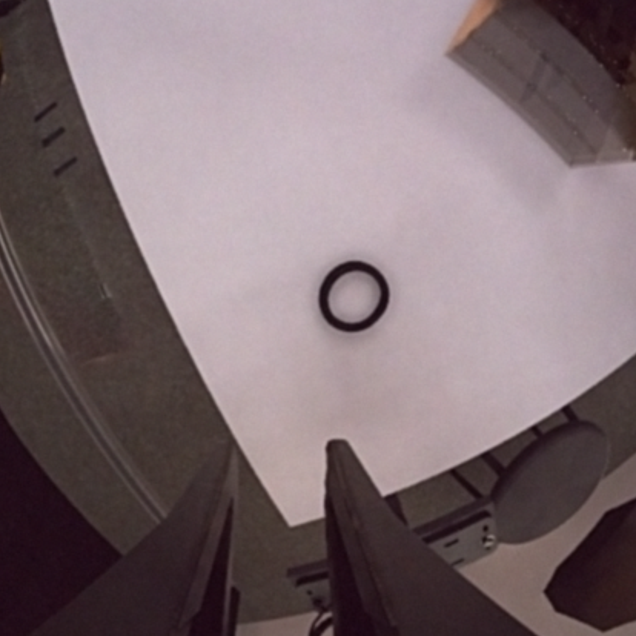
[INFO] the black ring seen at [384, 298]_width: 0.047 m
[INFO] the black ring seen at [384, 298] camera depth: 0.237 m
